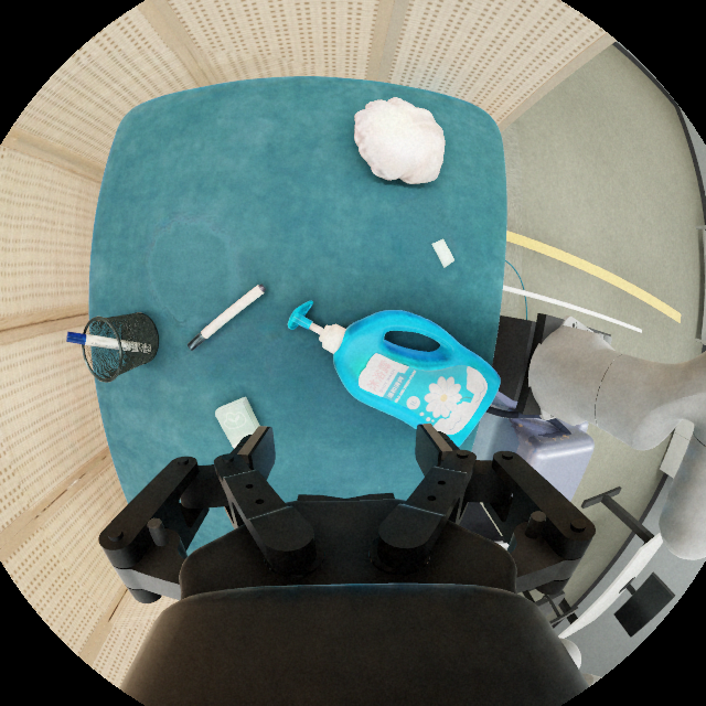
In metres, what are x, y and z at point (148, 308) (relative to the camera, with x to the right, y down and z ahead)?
(-0.322, -0.070, 0.360)

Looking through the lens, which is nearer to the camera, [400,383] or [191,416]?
[400,383]

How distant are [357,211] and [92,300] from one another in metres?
0.485

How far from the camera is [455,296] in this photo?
38.4 cm

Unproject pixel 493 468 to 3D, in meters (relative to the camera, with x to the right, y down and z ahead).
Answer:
(0.056, 0.046, 0.096)

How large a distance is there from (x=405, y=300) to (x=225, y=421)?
31.6cm

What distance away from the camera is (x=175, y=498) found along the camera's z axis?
2.89 inches

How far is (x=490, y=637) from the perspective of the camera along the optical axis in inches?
0.62

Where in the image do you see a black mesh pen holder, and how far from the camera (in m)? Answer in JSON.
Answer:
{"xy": [134, 328], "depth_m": 0.312}

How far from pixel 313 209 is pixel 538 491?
38.6 cm

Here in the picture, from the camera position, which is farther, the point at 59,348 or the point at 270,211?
the point at 59,348

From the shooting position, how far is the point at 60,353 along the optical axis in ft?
1.623

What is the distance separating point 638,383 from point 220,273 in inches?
21.88

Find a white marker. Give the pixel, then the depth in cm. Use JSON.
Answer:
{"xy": [228, 313], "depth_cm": 35.7}

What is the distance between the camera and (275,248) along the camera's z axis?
357mm

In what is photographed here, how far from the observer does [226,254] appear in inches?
13.92

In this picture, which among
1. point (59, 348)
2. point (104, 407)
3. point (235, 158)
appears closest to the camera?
point (235, 158)

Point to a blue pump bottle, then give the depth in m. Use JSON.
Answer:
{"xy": [418, 386], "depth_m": 0.344}

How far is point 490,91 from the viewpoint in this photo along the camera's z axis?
533 millimetres

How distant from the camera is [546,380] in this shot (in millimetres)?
362
